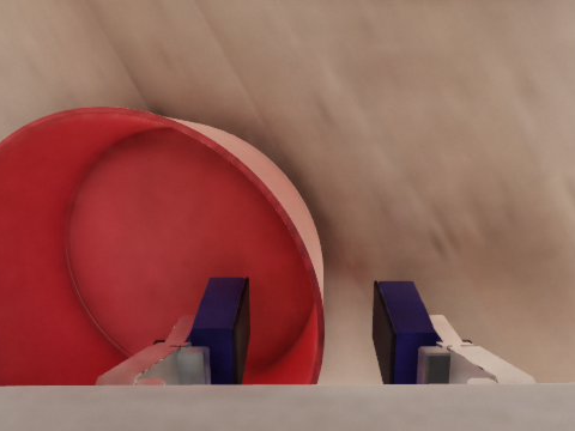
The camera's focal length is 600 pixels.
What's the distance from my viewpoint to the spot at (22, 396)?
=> 10cm.
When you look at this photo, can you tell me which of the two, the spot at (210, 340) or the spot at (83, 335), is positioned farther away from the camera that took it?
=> The spot at (83, 335).
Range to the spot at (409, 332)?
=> 14cm.
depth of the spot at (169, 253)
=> 21cm.
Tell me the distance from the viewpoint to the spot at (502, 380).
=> 12cm.
